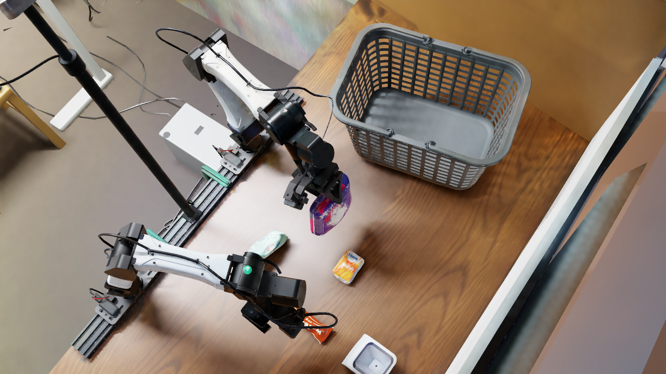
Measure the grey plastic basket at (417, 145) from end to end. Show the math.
Actual span ≈ 44.0 cm
Opposite edges: (337, 75), (515, 134)
Span in the image = sqrt((515 - 337)^2 + (134 - 75)^2) = 188 px
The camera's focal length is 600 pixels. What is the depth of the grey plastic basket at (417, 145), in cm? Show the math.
Distance = focal length * actual span / span in the image = 600 * 44.0 / 188 = 140.4 cm
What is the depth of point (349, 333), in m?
1.49
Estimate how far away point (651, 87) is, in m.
1.32
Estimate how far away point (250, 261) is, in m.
1.16
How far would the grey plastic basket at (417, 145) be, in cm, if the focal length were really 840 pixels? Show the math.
Distance = focal length * actual span / span in the image = 840 * 44.0 / 188 = 196.6 cm
